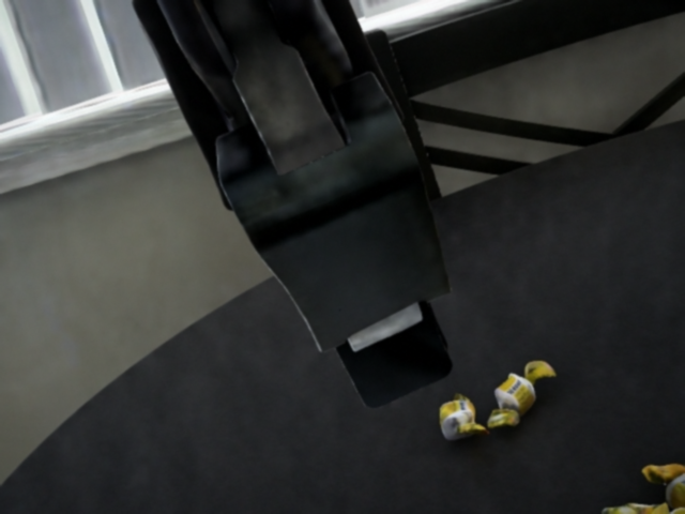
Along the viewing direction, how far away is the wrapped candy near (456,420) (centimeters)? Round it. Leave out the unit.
58

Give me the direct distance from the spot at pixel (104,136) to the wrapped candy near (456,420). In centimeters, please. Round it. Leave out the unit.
64

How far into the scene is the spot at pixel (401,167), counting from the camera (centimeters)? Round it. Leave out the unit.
17

